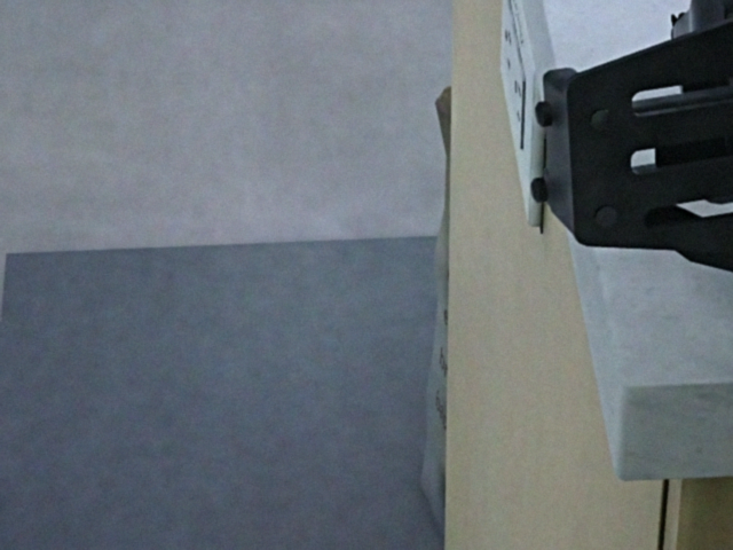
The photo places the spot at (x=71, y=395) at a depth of 208 centimeters.
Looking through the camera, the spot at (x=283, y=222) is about 226 centimeters away.
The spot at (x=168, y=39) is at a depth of 249 centimeters.
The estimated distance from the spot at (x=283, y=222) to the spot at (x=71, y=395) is 28 centimeters.
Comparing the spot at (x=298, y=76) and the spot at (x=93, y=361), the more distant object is the spot at (x=298, y=76).
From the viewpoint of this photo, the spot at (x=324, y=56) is 247 centimeters away.
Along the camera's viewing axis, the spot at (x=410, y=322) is 215 centimeters out.
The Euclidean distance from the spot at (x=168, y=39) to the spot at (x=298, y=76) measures 14 centimeters.
